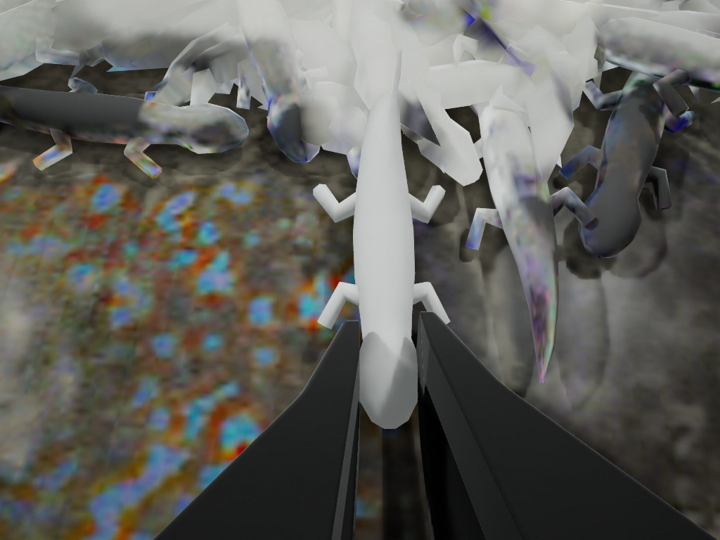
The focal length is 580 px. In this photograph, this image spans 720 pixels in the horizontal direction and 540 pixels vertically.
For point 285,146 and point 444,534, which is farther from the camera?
point 285,146

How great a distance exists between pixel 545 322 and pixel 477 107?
6.2cm

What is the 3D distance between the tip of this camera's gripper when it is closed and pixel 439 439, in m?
0.024

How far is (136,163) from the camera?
0.149 m

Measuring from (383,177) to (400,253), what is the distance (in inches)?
0.69

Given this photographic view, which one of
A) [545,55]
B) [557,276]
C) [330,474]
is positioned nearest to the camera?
[330,474]

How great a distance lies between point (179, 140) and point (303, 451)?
0.105 metres

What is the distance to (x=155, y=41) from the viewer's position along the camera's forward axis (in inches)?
6.18

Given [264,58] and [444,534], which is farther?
[264,58]

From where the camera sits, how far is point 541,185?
134mm

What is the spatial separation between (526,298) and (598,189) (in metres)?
0.036

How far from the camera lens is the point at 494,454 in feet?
0.206

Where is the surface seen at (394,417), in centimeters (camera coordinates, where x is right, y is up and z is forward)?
(0.7, -2.9, 11.3)

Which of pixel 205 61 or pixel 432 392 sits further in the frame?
pixel 205 61

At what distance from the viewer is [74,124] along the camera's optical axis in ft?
0.488

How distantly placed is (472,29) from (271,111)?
5.7 cm

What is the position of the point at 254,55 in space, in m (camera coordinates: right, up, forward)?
(-0.028, 0.056, 0.152)

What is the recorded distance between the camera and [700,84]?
0.141 meters

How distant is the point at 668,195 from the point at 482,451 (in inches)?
4.33

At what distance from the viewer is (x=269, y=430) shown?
7.3 cm

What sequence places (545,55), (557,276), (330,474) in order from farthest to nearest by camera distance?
(545,55)
(557,276)
(330,474)

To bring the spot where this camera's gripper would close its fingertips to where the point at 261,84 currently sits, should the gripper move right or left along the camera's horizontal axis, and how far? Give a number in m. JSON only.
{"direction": "left", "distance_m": 0.032}

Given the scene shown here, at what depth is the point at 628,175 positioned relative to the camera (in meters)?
0.140

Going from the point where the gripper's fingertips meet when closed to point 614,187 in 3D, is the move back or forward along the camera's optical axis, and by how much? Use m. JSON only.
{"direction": "forward", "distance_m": 0.020}

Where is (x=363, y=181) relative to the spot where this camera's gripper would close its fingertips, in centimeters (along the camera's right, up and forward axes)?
(-0.5, 3.4, 0.9)

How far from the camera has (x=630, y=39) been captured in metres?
0.146

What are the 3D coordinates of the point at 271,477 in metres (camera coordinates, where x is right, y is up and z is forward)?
(-0.010, -0.023, 0.063)
